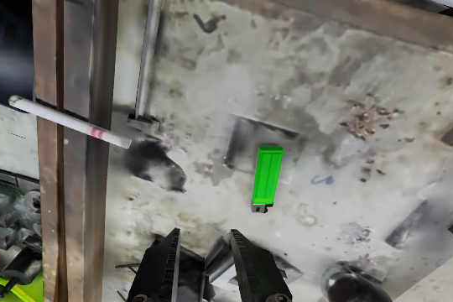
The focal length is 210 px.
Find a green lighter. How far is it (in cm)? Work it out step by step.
Position in the image: (268, 184)
Endpoints: (254, 177), (277, 181)
Span in the image = √((277 − 254)² + (181 − 177)²) = 23 px
Real span ≈ 2.3 cm
Depth = focal length × real span ÷ span in the image = 210 × 2.3 ÷ 23 = 21.0 cm
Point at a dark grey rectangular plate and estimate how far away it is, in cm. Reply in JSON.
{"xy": [11, 215], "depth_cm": 25.9}
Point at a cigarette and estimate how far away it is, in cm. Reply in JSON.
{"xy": [25, 103], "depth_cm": 14.6}
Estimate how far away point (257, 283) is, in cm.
7.7
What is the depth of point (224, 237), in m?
0.260
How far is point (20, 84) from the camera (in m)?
0.175
